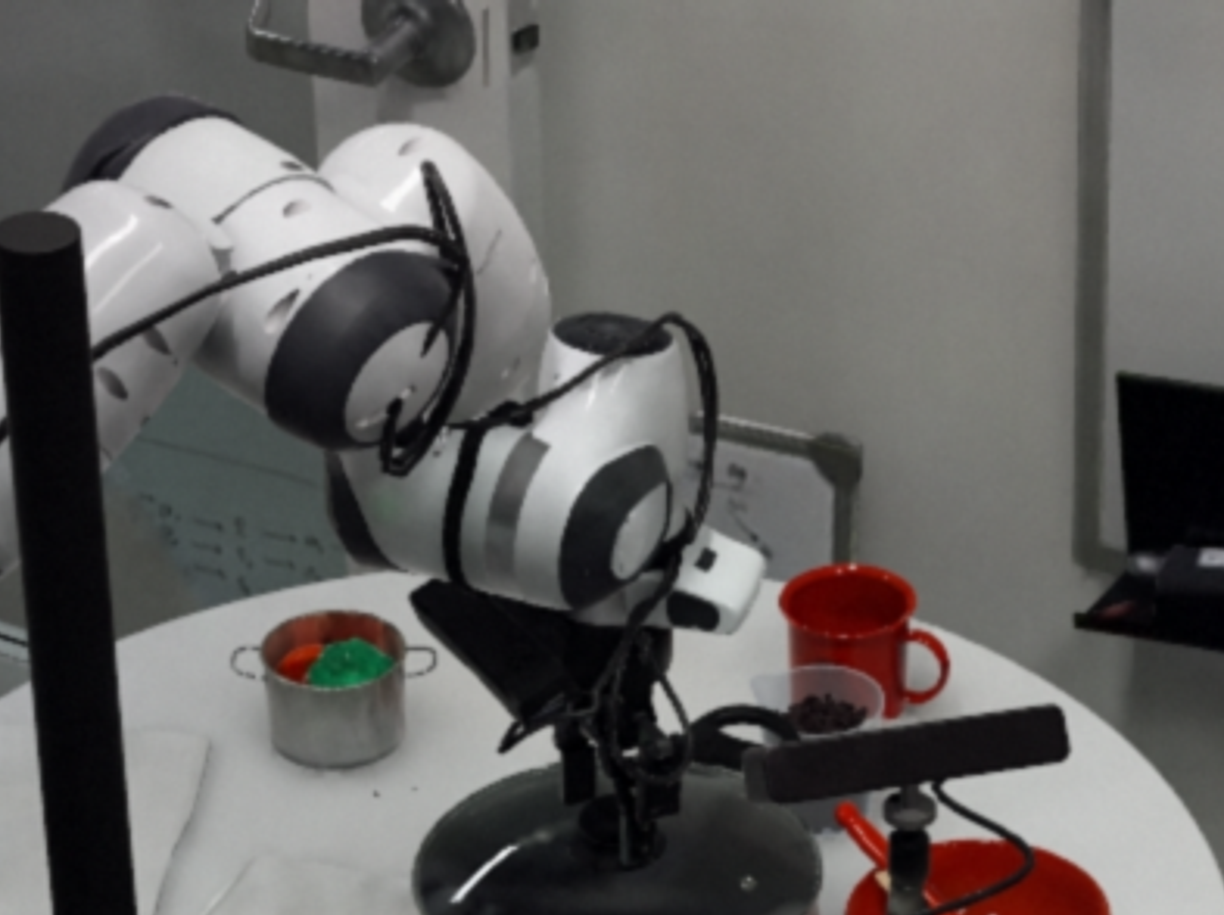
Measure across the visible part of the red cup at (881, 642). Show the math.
Physical size ≈ 12.5 cm
Edges: (781, 589), (948, 678)
Size in the image = sqrt((948 - 781)^2 + (678 - 589)^2) = 189 px
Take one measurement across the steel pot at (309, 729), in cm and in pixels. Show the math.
Physical size ≈ 11.2 cm
Edges: (309, 613), (384, 758)
Size in the image = sqrt((384 - 309)^2 + (758 - 613)^2) = 163 px
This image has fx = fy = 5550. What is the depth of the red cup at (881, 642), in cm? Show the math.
Distance = focal length * physical size / size in the image = 5550 * 12.5 / 189 = 367.1 cm
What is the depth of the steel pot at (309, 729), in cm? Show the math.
Distance = focal length * physical size / size in the image = 5550 * 11.2 / 163 = 381.3 cm
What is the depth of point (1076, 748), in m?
3.637
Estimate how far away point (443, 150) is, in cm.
277.2
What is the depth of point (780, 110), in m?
4.074
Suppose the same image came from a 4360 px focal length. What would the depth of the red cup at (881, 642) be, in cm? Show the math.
Distance = focal length * physical size / size in the image = 4360 * 12.5 / 189 = 288.4 cm
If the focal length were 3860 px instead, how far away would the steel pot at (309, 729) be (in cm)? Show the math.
Distance = focal length * physical size / size in the image = 3860 * 11.2 / 163 = 265.2 cm
